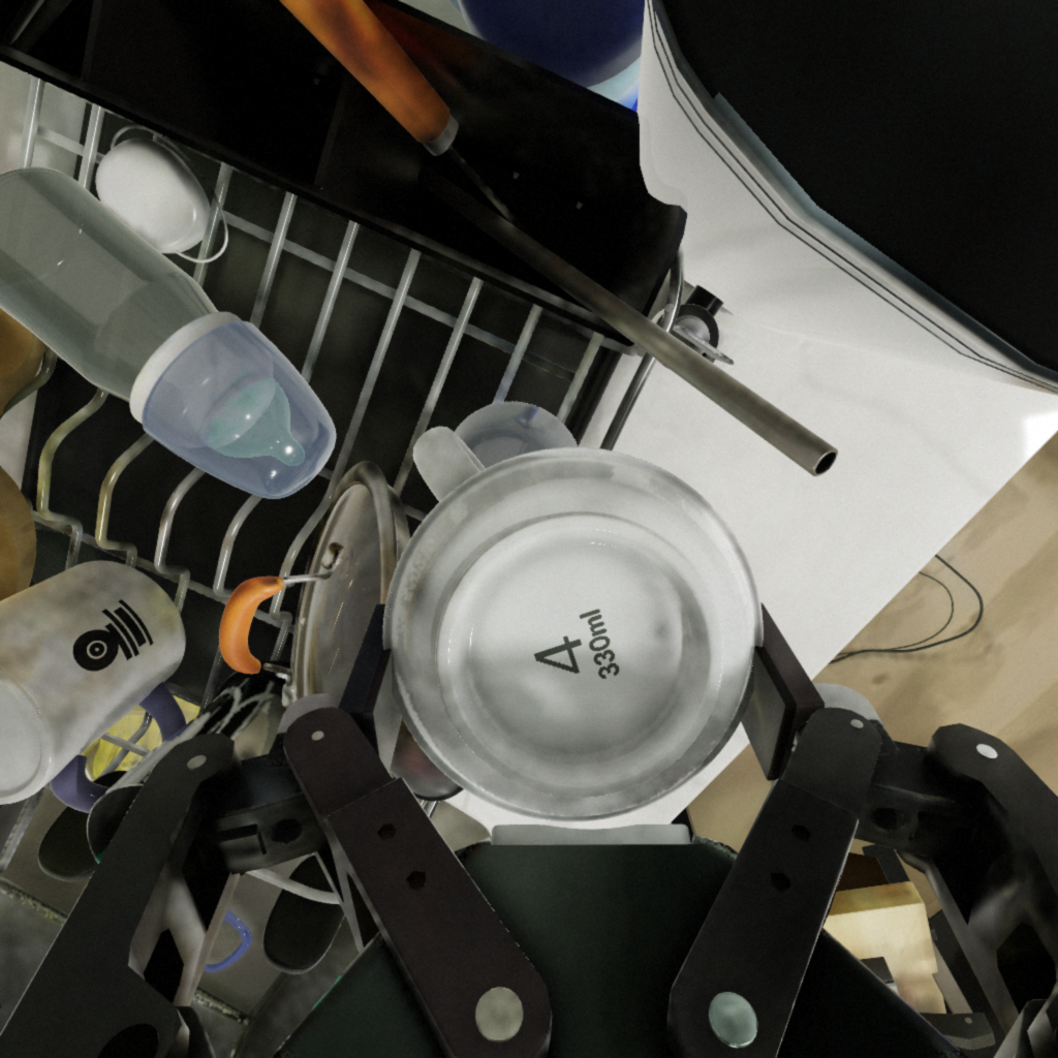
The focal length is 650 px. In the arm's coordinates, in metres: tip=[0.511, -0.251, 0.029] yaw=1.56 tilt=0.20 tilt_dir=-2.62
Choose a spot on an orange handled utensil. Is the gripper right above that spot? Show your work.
Orange handled utensil: at (373, 53)
Spot straight below the gripper: (576, 514)
Error right in the image ≈ -0.058 m
Error up in the image ≈ 0.139 m
Image right, in the arm's axes = (cos(yaw), sin(yaw)) = (cos(1.56), sin(1.56)) = (0.011, 1.000)
Image up, in the arm's axes = (-sin(yaw), cos(yaw)) = (-1.000, 0.011)
Move = error right × image right + error up × image up = -0.058 × (0.011, 1.000) + 0.139 × (-1.000, 0.011) = (-0.140, -0.056) m
New position = tip + move = (0.511, -0.251) + (-0.140, -0.056) = (0.371, -0.307) m
Distance to move = √((-0.140)² + (-0.056)²) = 0.151 m
Lined up (within 0.02 m)? 0.151 ≥ 0.02, so no
